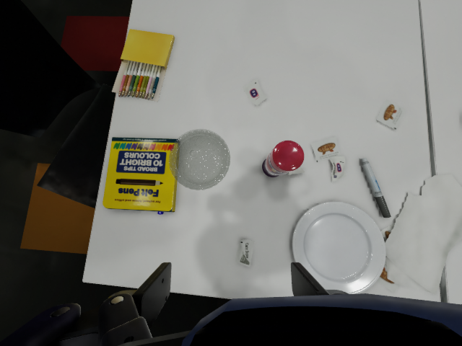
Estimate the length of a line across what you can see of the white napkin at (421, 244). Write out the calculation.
True span ≈ 25.9 cm
Endpoints: (403, 285), (452, 176)
Span in the image = √((452 − 403)² + (285 − 176)²) = 120 px
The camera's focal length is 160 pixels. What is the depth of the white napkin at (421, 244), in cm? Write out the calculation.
Distance = focal length × true span ÷ span in the image = 160 × 25.9 ÷ 120 = 34.5 cm
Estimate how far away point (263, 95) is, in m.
0.388
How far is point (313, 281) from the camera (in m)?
0.087
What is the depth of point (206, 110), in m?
0.394
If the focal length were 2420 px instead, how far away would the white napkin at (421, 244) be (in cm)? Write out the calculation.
Distance = focal length × true span ÷ span in the image = 2420 × 25.9 ÷ 120 = 522.3 cm
